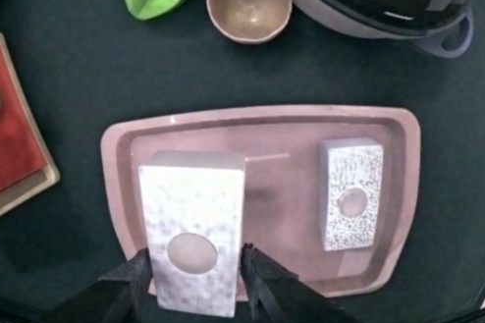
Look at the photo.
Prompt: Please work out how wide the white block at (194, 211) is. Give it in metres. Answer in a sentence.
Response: To fit around the white block at (194, 211), the fingers should spread 0.036 metres.

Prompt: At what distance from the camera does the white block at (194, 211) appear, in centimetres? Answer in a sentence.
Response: From where the picture was taken, the white block at (194, 211) is about 9.3 centimetres away.

